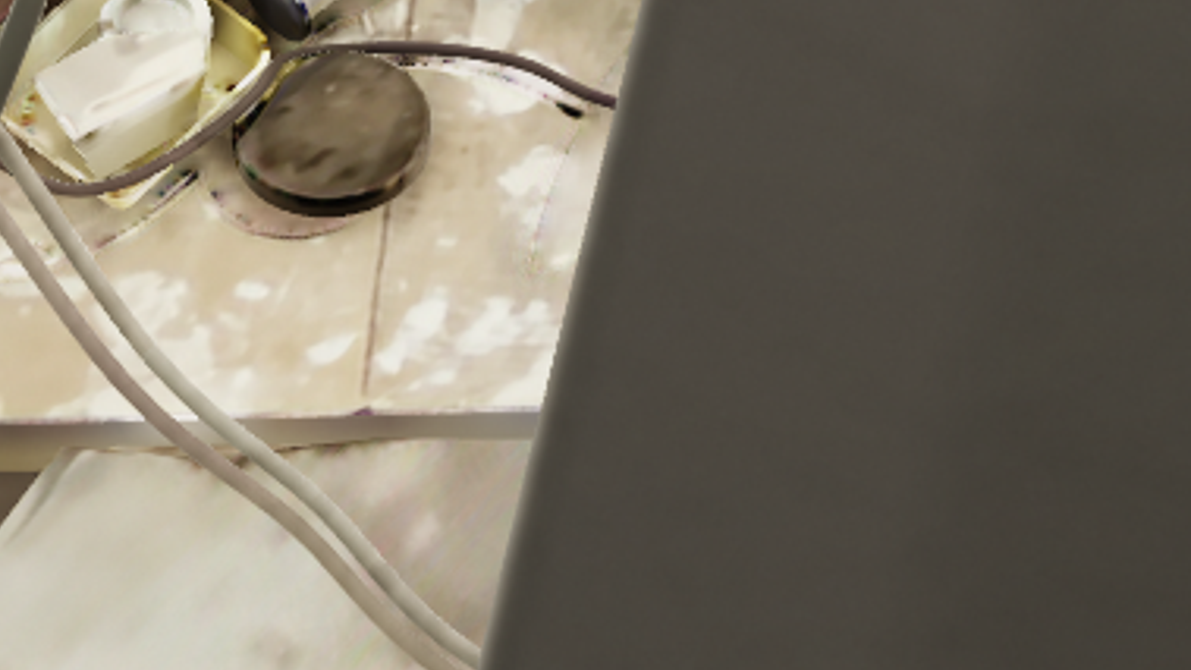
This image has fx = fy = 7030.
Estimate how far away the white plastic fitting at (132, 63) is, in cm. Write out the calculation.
Physical size ≈ 3.8 cm
Opposite edges: (100, 15), (179, 132)
Size in the image = sqrt((179 - 100)^2 + (132 - 15)^2) = 141 px
Depth = focal length * physical size / size in the image = 7030 * 3.8 / 141 = 189.5 cm
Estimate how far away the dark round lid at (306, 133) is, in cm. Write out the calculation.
Physical size ≈ 5.3 cm
Opposite edges: (233, 133), (433, 133)
Size in the image = 433 - 233 = 200 px
Depth = focal length * physical size / size in the image = 7030 * 5.3 / 200 = 186.3 cm
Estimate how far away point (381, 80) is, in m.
1.862
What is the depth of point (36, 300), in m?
1.828
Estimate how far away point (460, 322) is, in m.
1.817
